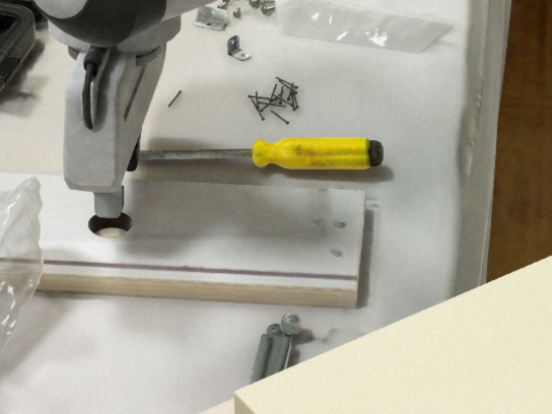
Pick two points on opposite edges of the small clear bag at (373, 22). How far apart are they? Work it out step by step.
True size: about 13.4 cm
Edge pixels: (277, 9), (441, 32)
Size in pixels = sqrt((441 - 277)^2 + (32 - 9)^2) = 166 px
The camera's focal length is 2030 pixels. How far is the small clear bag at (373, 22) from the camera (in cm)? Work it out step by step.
Distance from the camera = focal length * true size / size in pixels = 2030 * 13.4 / 166 = 163.9 cm
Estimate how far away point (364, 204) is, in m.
1.408
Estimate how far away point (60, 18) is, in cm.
117.8
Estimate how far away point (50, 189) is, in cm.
141.6
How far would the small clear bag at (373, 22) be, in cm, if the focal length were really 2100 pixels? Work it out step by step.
Distance from the camera = focal length * true size / size in pixels = 2100 * 13.4 / 166 = 169.5 cm
